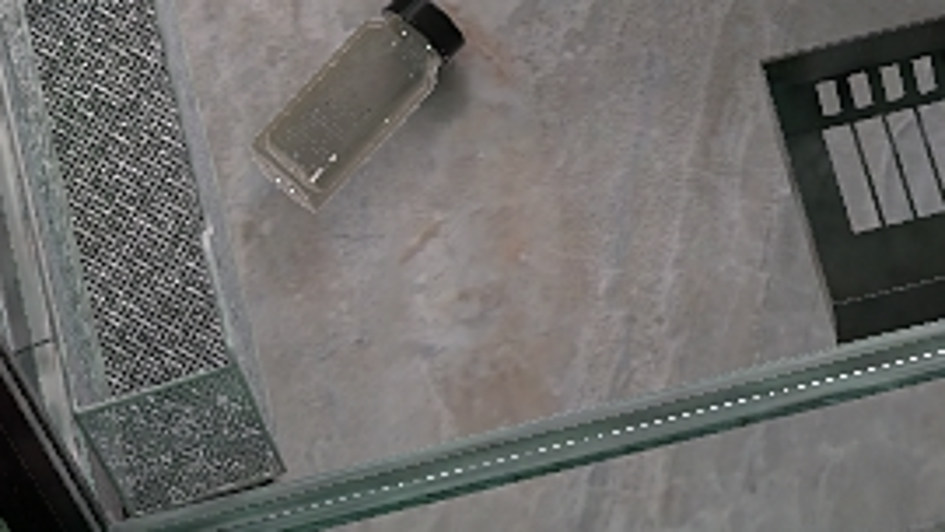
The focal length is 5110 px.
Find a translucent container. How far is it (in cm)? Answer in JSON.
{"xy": [358, 71], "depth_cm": 251.6}
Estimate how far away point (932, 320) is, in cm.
212.5
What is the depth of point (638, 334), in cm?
248.7
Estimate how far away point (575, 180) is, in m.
2.52
